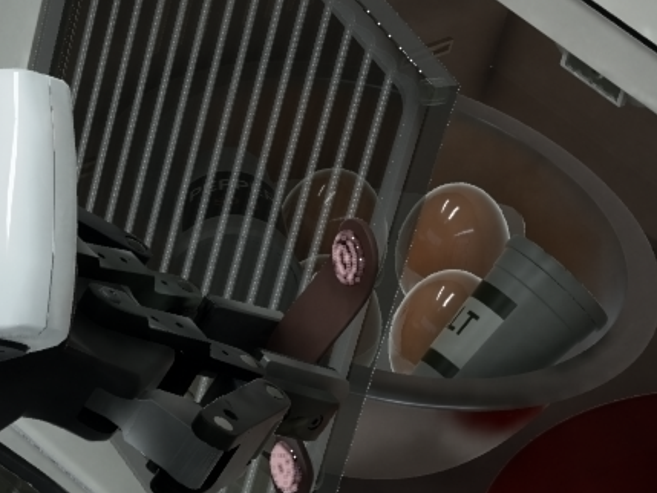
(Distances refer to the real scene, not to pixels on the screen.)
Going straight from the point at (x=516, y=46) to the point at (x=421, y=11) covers 0.06 m.
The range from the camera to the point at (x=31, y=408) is 0.97 m.
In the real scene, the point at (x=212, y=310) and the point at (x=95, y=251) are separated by 0.05 m, point to point.
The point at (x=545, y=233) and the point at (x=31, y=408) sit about 0.40 m from each other.
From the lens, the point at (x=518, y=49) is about 1.46 m away.
